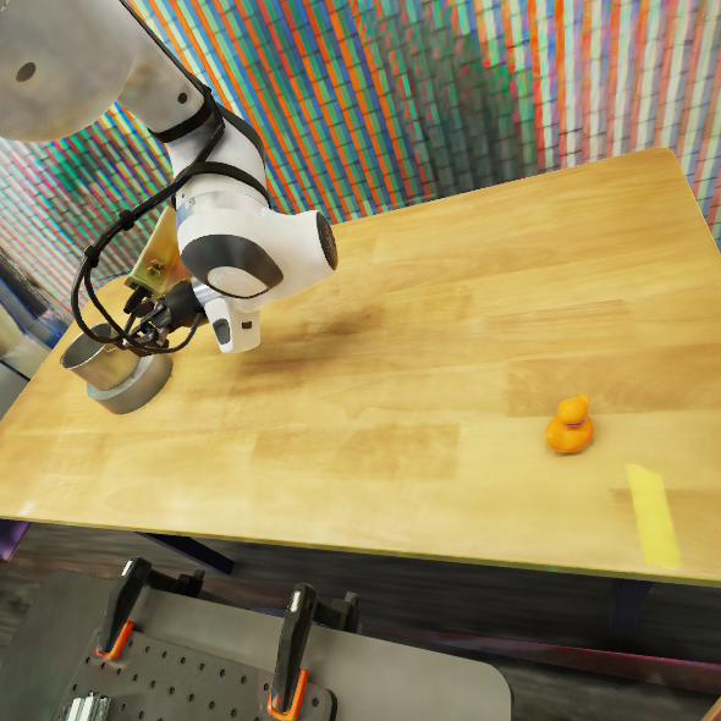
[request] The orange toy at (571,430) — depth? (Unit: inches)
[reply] 16.7 in
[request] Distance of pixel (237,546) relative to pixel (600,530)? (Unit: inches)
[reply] 47.1 in
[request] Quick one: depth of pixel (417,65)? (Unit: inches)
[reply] 33.4 in
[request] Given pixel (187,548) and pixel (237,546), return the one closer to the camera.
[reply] pixel (187,548)
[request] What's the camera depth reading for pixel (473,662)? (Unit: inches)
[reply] 14.2 in
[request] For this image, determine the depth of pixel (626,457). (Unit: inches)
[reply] 16.4 in
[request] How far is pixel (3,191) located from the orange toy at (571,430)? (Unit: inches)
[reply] 60.4 in
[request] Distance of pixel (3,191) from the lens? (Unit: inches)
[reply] 47.8 in
